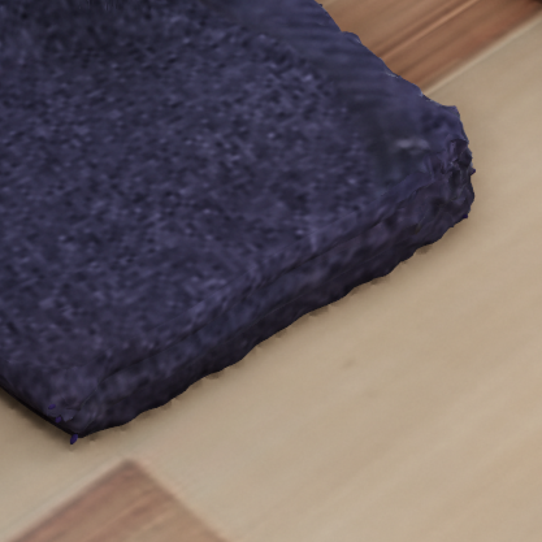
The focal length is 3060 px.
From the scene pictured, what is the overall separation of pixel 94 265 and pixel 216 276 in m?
0.021

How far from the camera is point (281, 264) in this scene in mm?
524

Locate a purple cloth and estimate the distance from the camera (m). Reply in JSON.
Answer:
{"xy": [108, 138], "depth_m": 0.545}

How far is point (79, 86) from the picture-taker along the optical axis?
21.85 inches

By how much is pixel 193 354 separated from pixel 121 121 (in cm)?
5.2

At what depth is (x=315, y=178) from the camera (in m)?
0.535

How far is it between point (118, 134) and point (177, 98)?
0.045ft

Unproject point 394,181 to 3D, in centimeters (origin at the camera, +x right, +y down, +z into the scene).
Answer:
(2.1, -1.6, 53.3)

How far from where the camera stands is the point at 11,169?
54.0cm

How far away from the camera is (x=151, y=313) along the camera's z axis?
0.513 metres

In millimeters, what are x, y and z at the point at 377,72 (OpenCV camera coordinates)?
(19, -36, 553)

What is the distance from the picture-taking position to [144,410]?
519 mm

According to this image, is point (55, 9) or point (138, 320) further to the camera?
point (55, 9)

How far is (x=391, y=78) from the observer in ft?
1.806

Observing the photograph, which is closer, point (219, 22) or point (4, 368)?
point (4, 368)

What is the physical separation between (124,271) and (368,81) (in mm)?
63

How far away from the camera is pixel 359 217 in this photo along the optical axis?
1.738 feet
